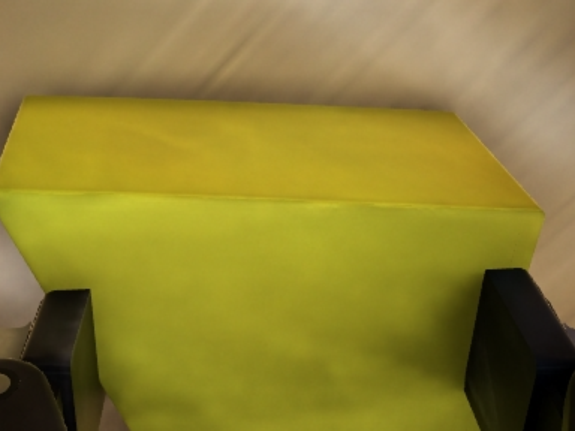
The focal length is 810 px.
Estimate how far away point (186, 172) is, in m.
0.11
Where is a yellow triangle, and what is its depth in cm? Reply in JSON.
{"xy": [352, 328], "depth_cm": 11.5}
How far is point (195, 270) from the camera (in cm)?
10.8
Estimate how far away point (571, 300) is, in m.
0.17
